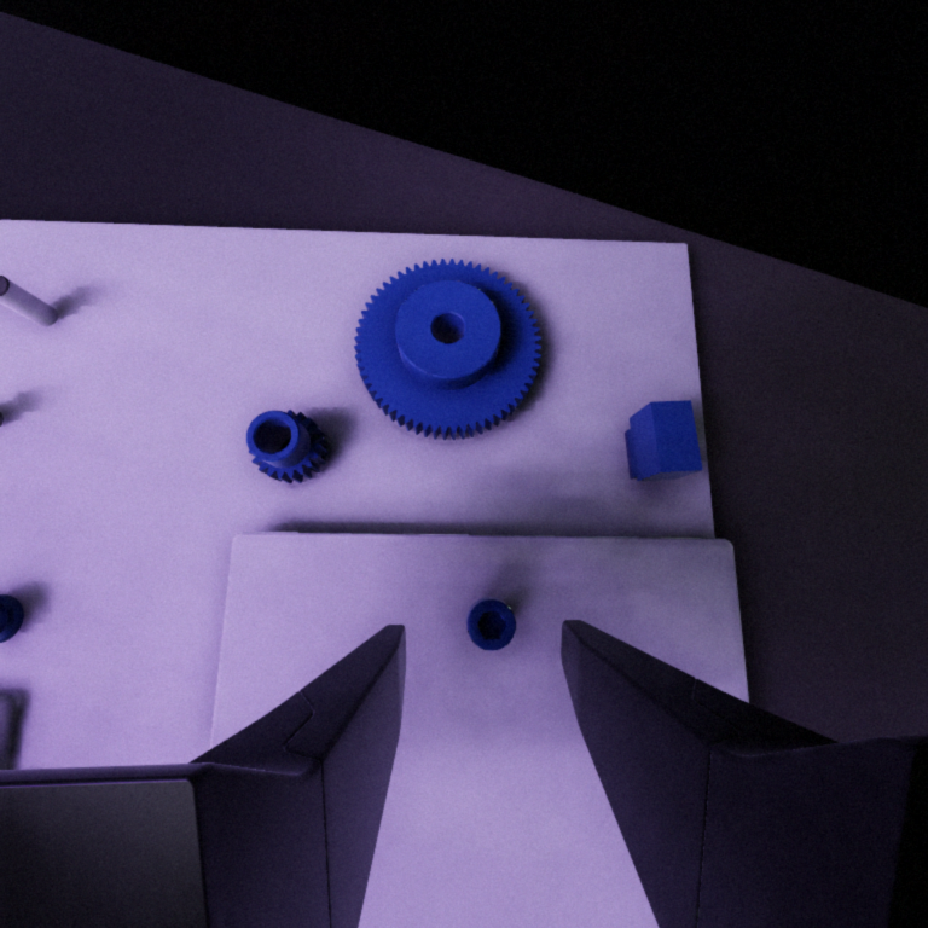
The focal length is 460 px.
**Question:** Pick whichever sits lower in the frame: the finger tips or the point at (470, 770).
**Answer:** The point at (470, 770).

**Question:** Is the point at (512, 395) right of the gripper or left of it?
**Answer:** right

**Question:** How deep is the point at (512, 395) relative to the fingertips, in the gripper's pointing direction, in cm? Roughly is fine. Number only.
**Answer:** 5

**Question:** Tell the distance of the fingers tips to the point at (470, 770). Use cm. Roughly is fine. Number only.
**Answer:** 5

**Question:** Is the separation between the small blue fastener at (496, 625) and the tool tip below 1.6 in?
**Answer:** Yes.

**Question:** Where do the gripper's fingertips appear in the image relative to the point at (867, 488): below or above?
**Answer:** Below.

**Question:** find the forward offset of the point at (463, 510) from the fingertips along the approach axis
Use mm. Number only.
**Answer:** 50

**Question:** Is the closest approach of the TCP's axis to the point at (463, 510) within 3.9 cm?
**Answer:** Yes.

